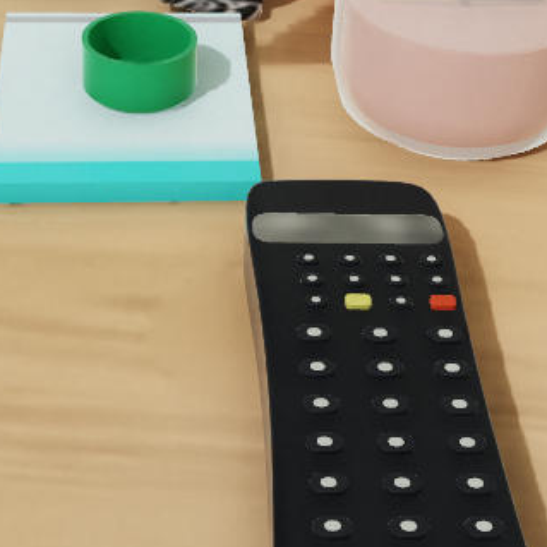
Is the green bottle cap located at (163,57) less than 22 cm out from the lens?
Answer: no
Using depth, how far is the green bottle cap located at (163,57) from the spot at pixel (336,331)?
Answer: 13.5 cm
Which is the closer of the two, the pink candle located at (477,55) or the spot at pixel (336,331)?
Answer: the spot at pixel (336,331)
